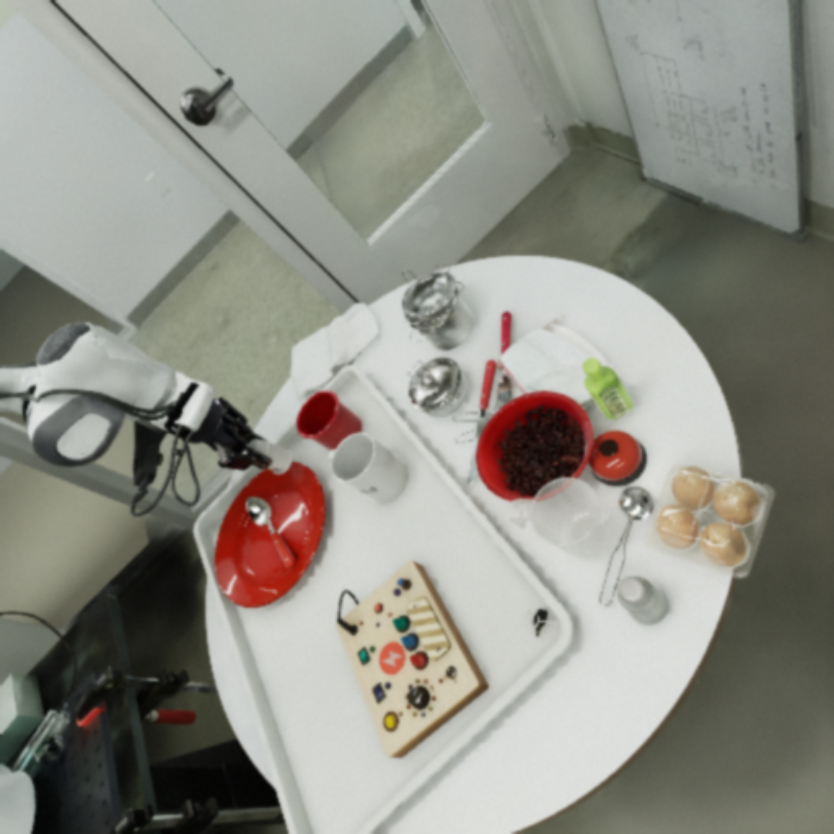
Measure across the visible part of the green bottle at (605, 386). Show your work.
Actual span ≈ 3.9 cm
Opposite edges: (591, 396), (618, 378)
Apparent span = √((618 − 591)² + (396 − 378)²) = 32 px
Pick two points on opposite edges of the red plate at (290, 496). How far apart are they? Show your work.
Actual span ≈ 25.5 cm
Opposite edges: (235, 604), (304, 465)
Apparent span = √((304 − 235)² + (604 − 465)²) = 155 px
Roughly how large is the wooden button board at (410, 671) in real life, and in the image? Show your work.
Actual span ≈ 19.7 cm
Opposite edges: (368, 594), (440, 726)
Apparent span = √((440 − 368)² + (726 − 594)²) = 150 px
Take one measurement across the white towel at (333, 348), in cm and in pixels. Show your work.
Actual span ≈ 21.1 cm
Opposite edges: (291, 378), (376, 320)
Apparent span = √((376 − 291)² + (378 − 320)²) = 103 px
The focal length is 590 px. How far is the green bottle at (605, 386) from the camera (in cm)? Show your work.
Depth = focal length × actual span ÷ apparent span = 590 × 3.9 ÷ 32 = 71.9 cm
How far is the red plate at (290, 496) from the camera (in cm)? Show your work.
Depth = focal length × actual span ÷ apparent span = 590 × 25.5 ÷ 155 = 97.1 cm
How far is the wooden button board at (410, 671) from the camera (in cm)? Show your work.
Depth = focal length × actual span ÷ apparent span = 590 × 19.7 ÷ 150 = 77.5 cm
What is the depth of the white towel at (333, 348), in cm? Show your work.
Depth = focal length × actual span ÷ apparent span = 590 × 21.1 ÷ 103 = 120.9 cm
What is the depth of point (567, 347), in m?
0.859
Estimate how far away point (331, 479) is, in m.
1.020
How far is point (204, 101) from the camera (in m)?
1.557
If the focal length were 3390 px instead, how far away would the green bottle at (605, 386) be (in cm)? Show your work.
Depth = focal length × actual span ÷ apparent span = 3390 × 3.9 ÷ 32 = 413.2 cm
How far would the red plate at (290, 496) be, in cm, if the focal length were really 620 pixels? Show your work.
Depth = focal length × actual span ÷ apparent span = 620 × 25.5 ÷ 155 = 102.0 cm
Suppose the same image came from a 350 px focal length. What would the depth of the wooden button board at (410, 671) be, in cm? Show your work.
Depth = focal length × actual span ÷ apparent span = 350 × 19.7 ÷ 150 = 46.0 cm
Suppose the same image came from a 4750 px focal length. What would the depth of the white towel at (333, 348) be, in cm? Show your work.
Depth = focal length × actual span ÷ apparent span = 4750 × 21.1 ÷ 103 = 973.1 cm
